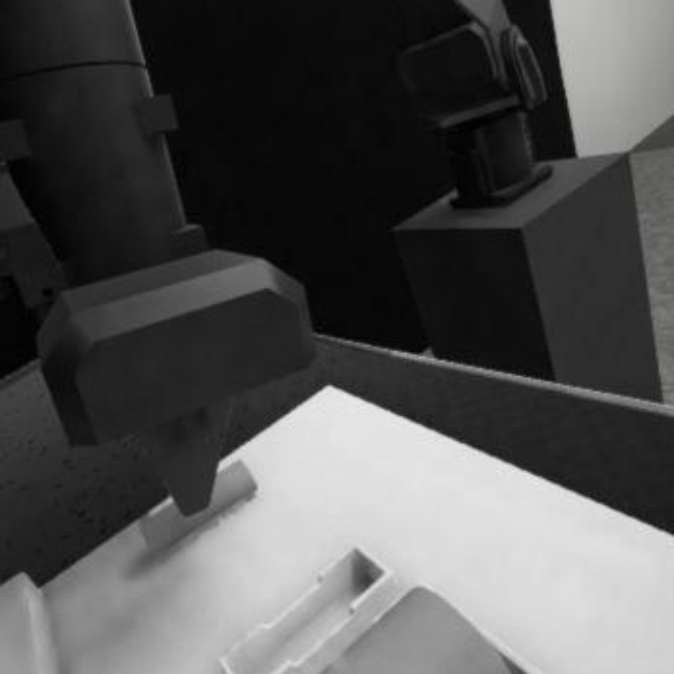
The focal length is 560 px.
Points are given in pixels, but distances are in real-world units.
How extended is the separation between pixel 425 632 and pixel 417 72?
1.326 feet

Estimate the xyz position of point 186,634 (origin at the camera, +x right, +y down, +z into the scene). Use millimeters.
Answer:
(-52, 102, 184)

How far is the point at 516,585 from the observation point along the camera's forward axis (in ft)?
0.54

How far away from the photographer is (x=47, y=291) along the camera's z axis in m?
0.16

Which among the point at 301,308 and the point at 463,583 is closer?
the point at 301,308

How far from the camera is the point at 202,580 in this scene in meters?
0.20

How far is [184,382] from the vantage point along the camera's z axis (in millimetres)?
119

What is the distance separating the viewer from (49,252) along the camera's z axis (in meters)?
0.16

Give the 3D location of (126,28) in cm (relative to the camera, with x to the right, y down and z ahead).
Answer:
(-6.4, -9.3, 16.5)

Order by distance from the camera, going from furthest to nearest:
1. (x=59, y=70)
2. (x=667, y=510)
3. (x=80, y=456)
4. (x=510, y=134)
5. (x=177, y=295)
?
1. (x=510, y=134)
2. (x=80, y=456)
3. (x=667, y=510)
4. (x=59, y=70)
5. (x=177, y=295)

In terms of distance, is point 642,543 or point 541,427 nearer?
point 642,543

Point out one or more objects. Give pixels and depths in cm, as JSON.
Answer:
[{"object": "small grey cylinder", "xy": [163, 537], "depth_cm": 21.8}]

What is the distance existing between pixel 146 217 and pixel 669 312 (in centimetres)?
180.3

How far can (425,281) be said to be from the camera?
540mm

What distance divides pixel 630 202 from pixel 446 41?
8.50 inches

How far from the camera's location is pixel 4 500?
326 mm

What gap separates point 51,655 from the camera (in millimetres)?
191

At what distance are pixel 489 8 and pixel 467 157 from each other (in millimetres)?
104
